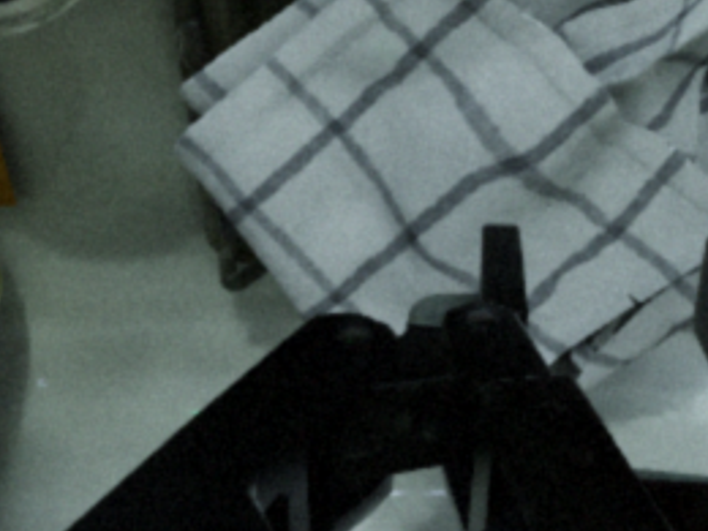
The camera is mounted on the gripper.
<question>Would you say the point at column 260, row 434 or the point at column 85, row 249 is farther from the camera?</question>
<answer>The point at column 85, row 249, it's more distant.</answer>
<question>Please determine how far apart the point at column 85, row 249 and the point at column 96, row 219 are.</question>
<answer>I'd say 1.8 cm.</answer>
<question>i need the depth for the point at column 396, row 314</question>
<answer>26.1 cm or so.</answer>
<question>For the log: distance between the point at column 627, row 423 and the point at column 396, row 314?</question>
<answer>approx 18.0 cm</answer>
<question>Does the point at column 96, row 219 lie beyond 70 cm of the camera?</question>
<answer>No.</answer>
<question>Work out how far the point at column 72, row 344 is from the camera's viewpoint.</question>
<answer>Somewhere near 40.2 cm.</answer>
<question>The point at column 123, row 189 — depth?</question>
<answer>It's roughly 35.3 cm from the lens.</answer>
